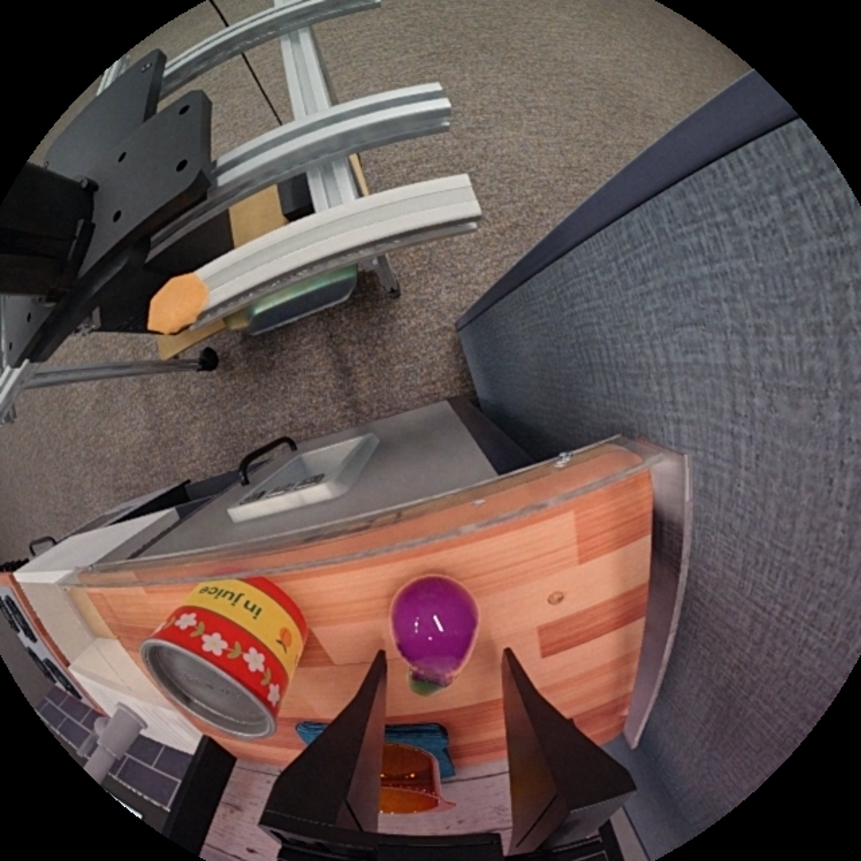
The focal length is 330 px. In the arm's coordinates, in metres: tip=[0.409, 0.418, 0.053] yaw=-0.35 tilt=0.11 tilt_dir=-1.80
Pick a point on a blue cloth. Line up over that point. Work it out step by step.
Blue cloth: at (427, 737)
Where the gripper would land: (442, 625)
Error right in the picture ≈ -0.007 m
Error up in the picture ≈ -0.105 m
Picture right, in the arm's axes = (cos(yaw), sin(yaw)) = (cos(-0.35), sin(-0.35)) = (0.939, -0.343)
Picture up, in the arm's axes = (-sin(yaw), cos(yaw)) = (0.343, 0.939)
Move = error right × picture right + error up × picture up = -0.007 × (0.939, -0.343) + (-0.105) × (0.343, 0.939) = (-0.043, -0.096) m
Target = tip + move = (0.409, 0.418) + (-0.043, -0.096) = (0.366, 0.322) m
Length of the move = √((-0.043)² + (-0.096)²) = 0.105 m
Lined up already (within 0.02 m)? 0.105 ≥ 0.02, so no
